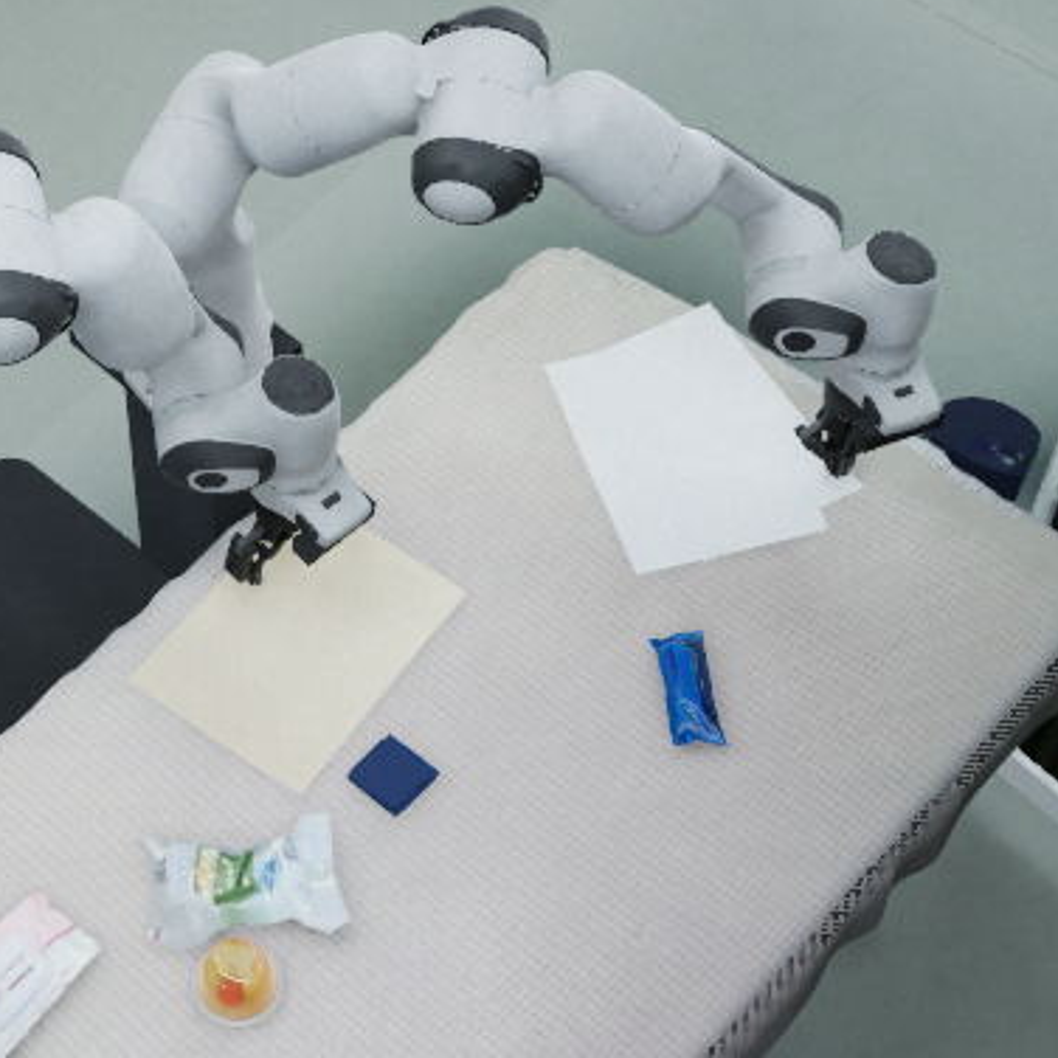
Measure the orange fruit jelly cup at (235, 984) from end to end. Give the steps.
True size ≈ 8.6 cm
Edges: (205, 1015), (269, 951)
Size in the image = √((269 − 205)² + (1015 − 951)²) = 91 px
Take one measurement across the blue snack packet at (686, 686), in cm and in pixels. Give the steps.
True size ≈ 11.2 cm
Edges: (675, 636), (698, 739)
Size in the image = √((698 − 675)² + (739 − 636)²) = 106 px
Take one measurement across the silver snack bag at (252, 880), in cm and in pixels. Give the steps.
True size ≈ 17.4 cm
Edges: (155, 892), (334, 871)
Size in the image = √((334 − 155)² + (892 − 871)²) = 180 px
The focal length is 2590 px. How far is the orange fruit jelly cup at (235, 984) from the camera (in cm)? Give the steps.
Depth = focal length × true size ÷ size in the image = 2590 × 8.6 ÷ 91 = 244.8 cm
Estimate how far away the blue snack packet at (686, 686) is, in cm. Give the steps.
Depth = focal length × true size ÷ size in the image = 2590 × 11.2 ÷ 106 = 273.7 cm
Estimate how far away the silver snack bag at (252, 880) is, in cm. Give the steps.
Depth = focal length × true size ÷ size in the image = 2590 × 17.4 ÷ 180 = 250.4 cm
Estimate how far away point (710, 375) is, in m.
2.85
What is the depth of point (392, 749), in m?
2.58
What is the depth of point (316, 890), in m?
2.47
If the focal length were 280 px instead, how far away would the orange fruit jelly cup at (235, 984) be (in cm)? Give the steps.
Depth = focal length × true size ÷ size in the image = 280 × 8.6 ÷ 91 = 26.5 cm
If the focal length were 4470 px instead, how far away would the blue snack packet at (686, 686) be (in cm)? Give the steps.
Depth = focal length × true size ÷ size in the image = 4470 × 11.2 ÷ 106 = 472.3 cm
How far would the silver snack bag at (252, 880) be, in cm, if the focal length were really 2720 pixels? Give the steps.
Depth = focal length × true size ÷ size in the image = 2720 × 17.4 ÷ 180 = 262.9 cm
